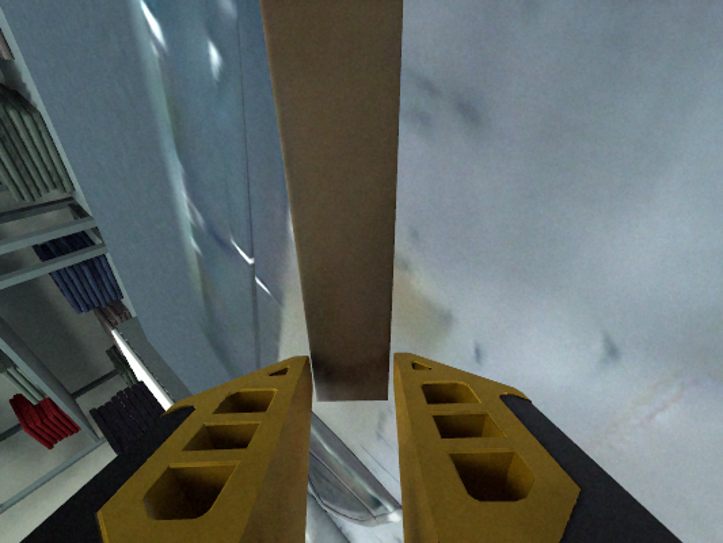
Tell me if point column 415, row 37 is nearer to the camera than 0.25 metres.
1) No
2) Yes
2)
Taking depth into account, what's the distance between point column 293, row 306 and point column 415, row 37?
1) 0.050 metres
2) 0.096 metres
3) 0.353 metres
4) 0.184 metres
4)
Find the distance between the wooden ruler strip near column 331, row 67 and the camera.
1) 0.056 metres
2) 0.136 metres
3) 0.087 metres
1)
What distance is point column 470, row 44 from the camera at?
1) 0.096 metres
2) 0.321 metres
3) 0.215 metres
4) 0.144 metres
1)
